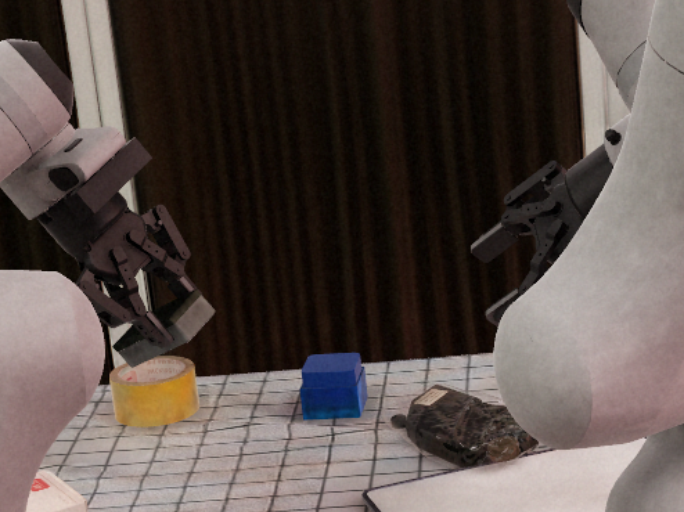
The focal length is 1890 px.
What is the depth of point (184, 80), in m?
2.452
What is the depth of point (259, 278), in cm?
252.9
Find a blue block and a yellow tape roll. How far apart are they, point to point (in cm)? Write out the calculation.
Blue block: at (334, 379), depth ≈ 202.9 cm
Yellow tape roll: at (154, 386), depth ≈ 205.3 cm
Difference in the image plane ≈ 19.7 cm
Depth difference = 205.3 - 202.9 = 2.4 cm
Straight-line distance = √(difference in the image plane² + depth difference²) = √(19.7² + 2.4²) = 19.8 cm
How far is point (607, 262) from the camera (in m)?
1.085
